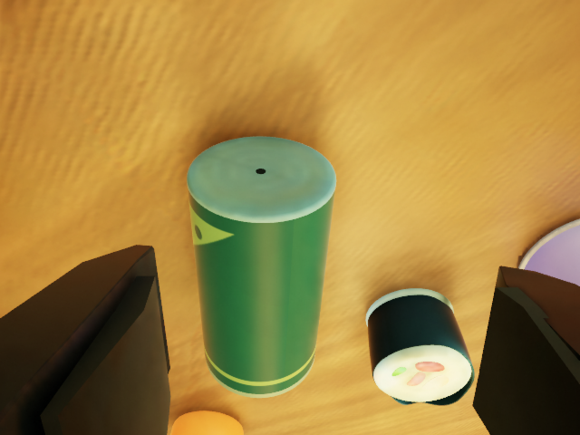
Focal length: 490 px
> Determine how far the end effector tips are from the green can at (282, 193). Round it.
5 cm
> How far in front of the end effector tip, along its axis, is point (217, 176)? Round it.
5 cm
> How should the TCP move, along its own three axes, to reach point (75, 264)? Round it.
9 cm to the left, 4 cm down, 9 cm forward
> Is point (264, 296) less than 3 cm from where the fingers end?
no
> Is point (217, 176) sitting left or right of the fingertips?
left
